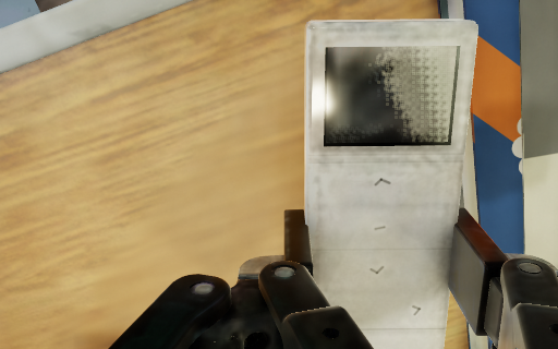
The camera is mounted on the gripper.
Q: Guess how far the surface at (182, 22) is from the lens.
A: Roughly 20.9 centimeters.
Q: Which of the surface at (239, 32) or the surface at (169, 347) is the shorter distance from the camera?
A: The surface at (169, 347).
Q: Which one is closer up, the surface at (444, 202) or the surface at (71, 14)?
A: The surface at (444, 202).
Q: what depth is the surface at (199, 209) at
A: Roughly 23.8 centimeters.
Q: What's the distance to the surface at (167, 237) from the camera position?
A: Roughly 24.3 centimeters.
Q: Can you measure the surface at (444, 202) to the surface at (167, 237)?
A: Roughly 13.7 centimeters.
